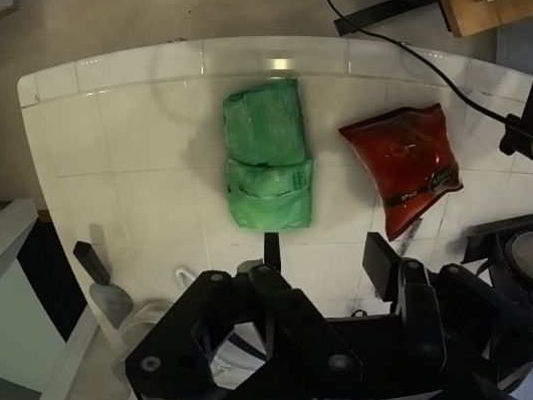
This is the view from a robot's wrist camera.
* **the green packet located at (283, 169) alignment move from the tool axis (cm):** left 1.2 and up 0.5
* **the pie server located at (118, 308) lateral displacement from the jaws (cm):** left 28.5
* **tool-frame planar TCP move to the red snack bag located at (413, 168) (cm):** right 11.2 and up 2.2
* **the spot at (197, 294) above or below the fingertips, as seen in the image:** below
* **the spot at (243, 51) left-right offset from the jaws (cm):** left 5.5
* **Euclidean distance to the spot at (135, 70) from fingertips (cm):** 27.7
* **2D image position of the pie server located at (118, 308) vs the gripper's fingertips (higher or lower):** lower
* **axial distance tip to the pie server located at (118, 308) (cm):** 23.6
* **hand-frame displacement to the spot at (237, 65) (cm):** left 6.2, up 11.8 and forward 17.8
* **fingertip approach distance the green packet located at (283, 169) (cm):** 17.9
